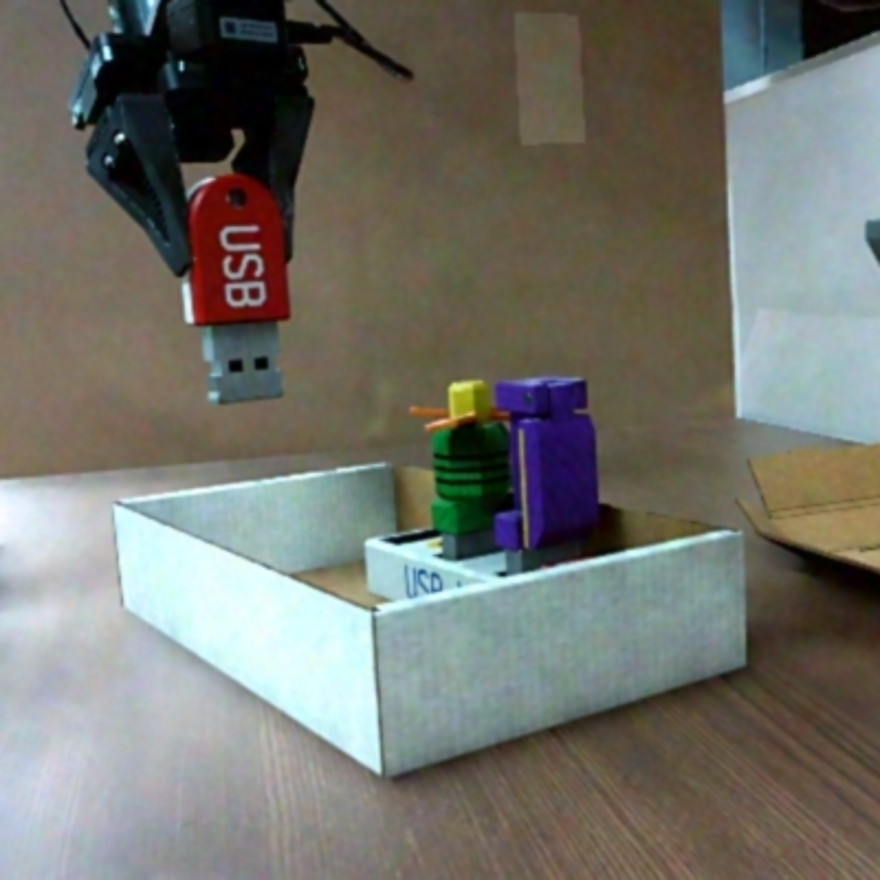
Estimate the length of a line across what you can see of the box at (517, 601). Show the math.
Actual span ≈ 25.5 cm
Endpoints: (187, 648), (743, 570)
Apparent span = √((743 - 187)² + (648 - 570)²) = 561 px
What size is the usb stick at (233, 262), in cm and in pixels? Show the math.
Actual span ≈ 10.7 cm
Endpoints: (226, 176), (245, 402)
Apparent span = √((245 - 226)² + (402 - 176)²) = 227 px
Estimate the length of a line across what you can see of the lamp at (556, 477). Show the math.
Actual span ≈ 4.0 cm
Endpoints: (513, 477), (597, 477)
Apparent span = 597 - 513 = 84 px
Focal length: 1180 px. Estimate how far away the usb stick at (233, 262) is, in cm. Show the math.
Depth = focal length × actual span / apparent span = 1180 × 10.7 / 227 = 55.6 cm
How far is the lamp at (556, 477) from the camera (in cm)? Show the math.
Depth = focal length × actual span / apparent span = 1180 × 4.0 / 84 = 56.2 cm
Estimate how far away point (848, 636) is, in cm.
53.4
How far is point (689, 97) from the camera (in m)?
1.327
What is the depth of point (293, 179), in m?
0.576
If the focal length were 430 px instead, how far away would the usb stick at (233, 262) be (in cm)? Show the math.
Depth = focal length × actual span / apparent span = 430 × 10.7 / 227 = 20.3 cm
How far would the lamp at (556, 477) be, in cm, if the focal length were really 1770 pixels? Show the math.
Depth = focal length × actual span / apparent span = 1770 × 4.0 / 84 = 84.3 cm
